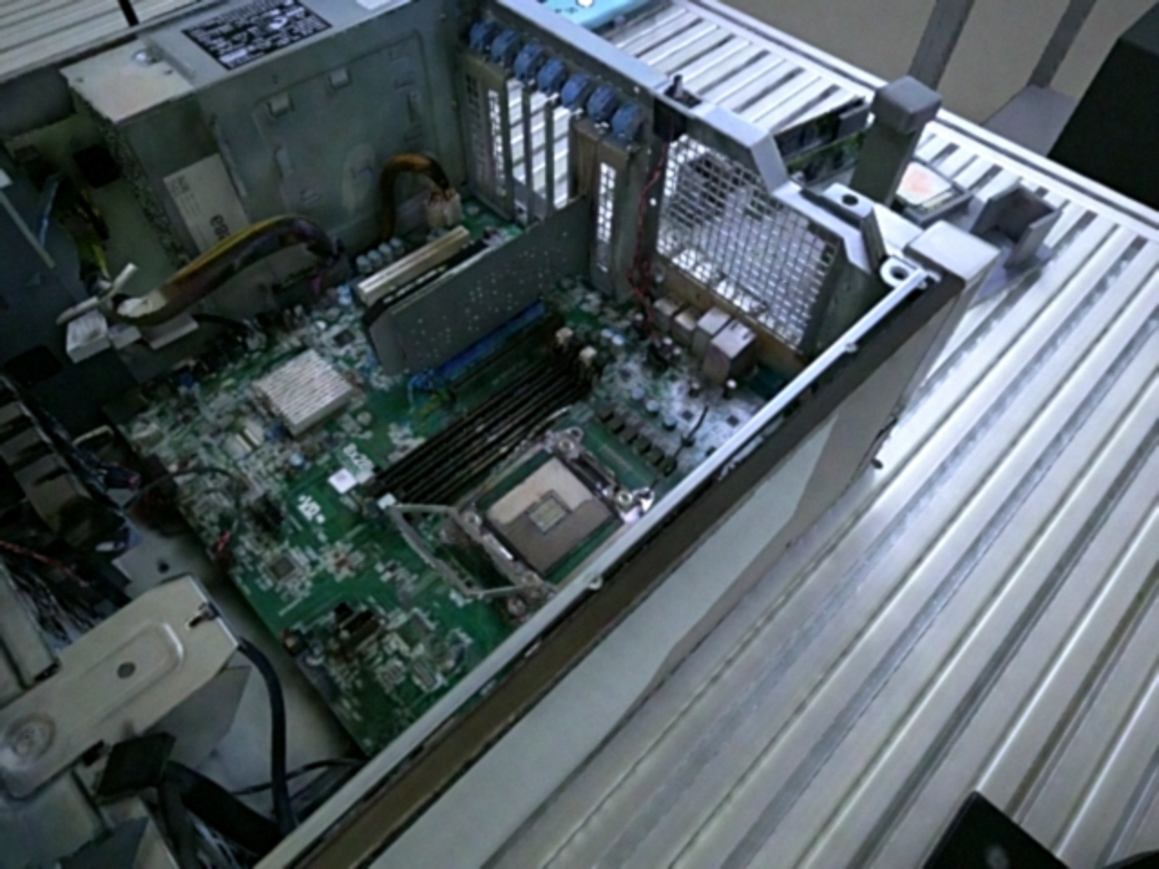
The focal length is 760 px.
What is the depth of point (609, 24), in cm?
72.1
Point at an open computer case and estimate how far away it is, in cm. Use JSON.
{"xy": [265, 495], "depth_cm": 41.3}
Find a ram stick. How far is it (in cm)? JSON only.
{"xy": [821, 129], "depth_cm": 61.7}
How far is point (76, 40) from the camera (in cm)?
71.2
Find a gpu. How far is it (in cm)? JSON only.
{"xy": [459, 297], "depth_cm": 43.3}
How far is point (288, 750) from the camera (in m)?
0.356
